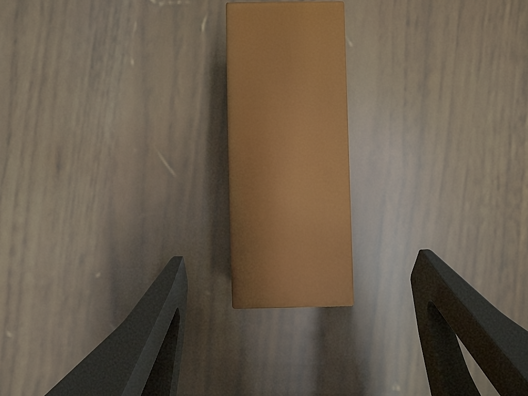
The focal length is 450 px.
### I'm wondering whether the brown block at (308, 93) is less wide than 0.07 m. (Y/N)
Y

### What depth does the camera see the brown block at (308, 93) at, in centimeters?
14.4 cm

